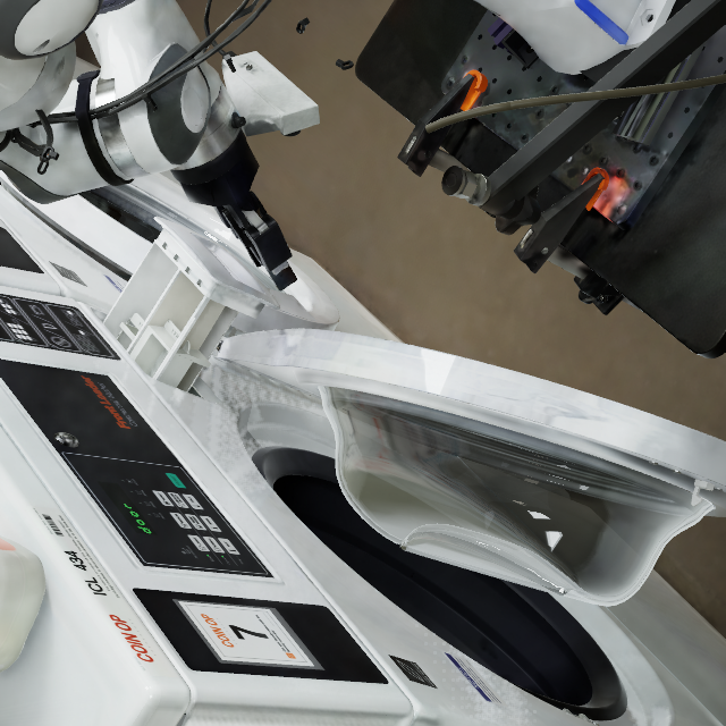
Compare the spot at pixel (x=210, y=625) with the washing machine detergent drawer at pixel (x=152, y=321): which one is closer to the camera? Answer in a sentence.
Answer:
In the depth comparison of the spot at pixel (x=210, y=625) and the washing machine detergent drawer at pixel (x=152, y=321), the closer one is the spot at pixel (x=210, y=625).
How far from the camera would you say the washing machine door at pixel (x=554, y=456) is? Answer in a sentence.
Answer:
From the lens, the washing machine door at pixel (x=554, y=456) is about 2.07 metres away.
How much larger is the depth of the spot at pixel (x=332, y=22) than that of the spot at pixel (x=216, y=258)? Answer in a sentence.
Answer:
Compared with the spot at pixel (x=216, y=258), the spot at pixel (x=332, y=22) is farther from the lens by 1.33 metres.
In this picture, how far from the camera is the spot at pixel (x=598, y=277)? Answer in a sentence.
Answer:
As far as I can tell, the spot at pixel (x=598, y=277) is 2.06 metres from the camera.
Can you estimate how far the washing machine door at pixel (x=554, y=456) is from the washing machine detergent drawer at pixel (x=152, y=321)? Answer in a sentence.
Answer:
A straight line from the washing machine detergent drawer at pixel (x=152, y=321) to the washing machine door at pixel (x=554, y=456) would be 0.44 metres long.
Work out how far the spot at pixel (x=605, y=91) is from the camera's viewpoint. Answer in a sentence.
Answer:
From the viewpoint of this photo, the spot at pixel (x=605, y=91) is 1.43 metres away.
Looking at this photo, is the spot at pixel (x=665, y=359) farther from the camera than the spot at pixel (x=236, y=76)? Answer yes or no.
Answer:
Yes.
